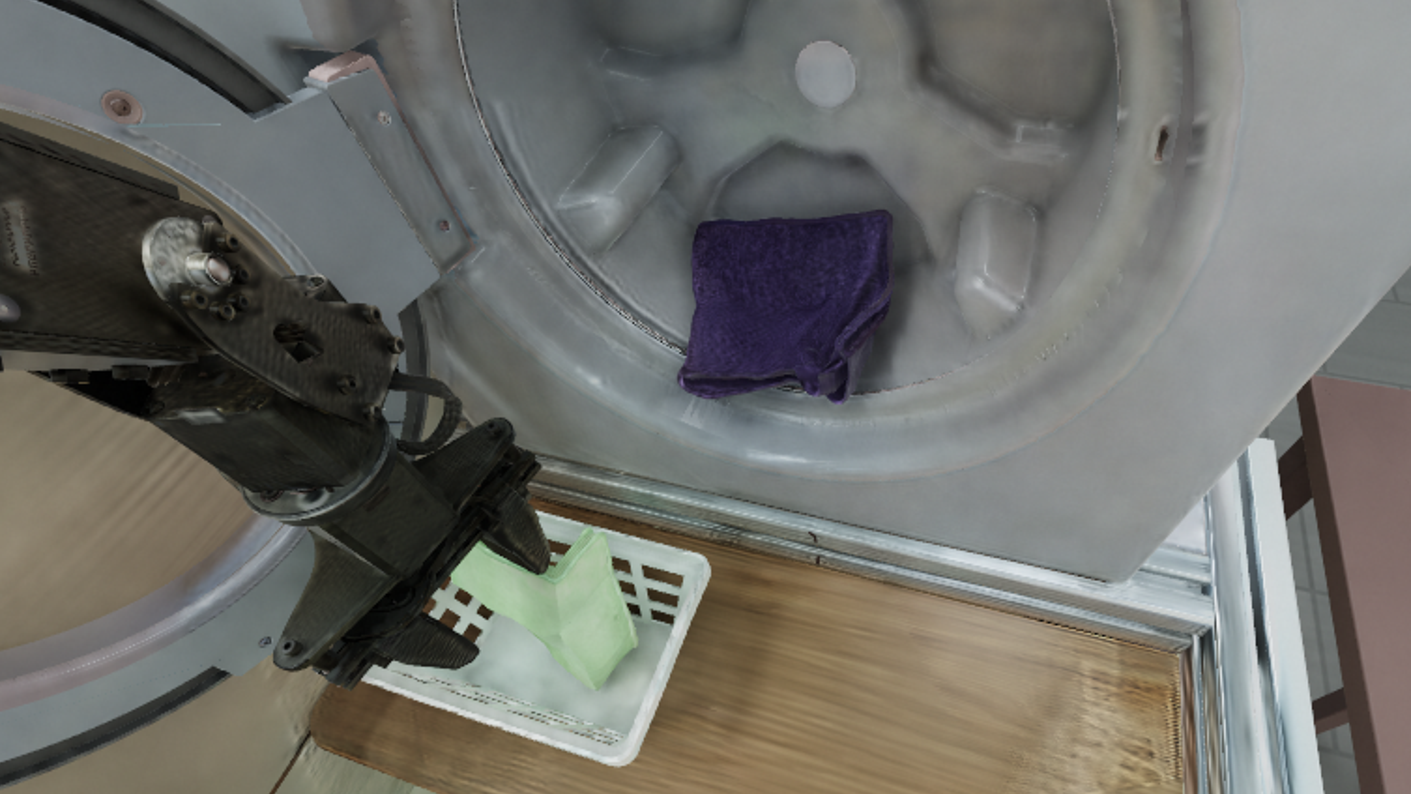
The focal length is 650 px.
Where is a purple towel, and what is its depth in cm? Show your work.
Position in the image: (826, 293)
Edges: (694, 300), (888, 308)
Size in pixels = √((888 − 694)² + (308 − 300)²) = 194 px
Real size ≈ 9.7 cm
Distance from the camera = focal length × real size ÷ size in pixels = 650 × 9.7 ÷ 194 = 32.5 cm
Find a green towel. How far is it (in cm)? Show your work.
Position in the image: (571, 615)
Edges: (528, 630), (604, 532)
Size in pixels = √((604 − 528)² + (630 − 532)²) = 124 px
Real size ≈ 5.6 cm
Distance from the camera = focal length × real size ÷ size in pixels = 650 × 5.6 ÷ 124 = 29.4 cm
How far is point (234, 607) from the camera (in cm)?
24.9
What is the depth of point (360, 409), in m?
0.17
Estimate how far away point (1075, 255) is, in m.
0.23
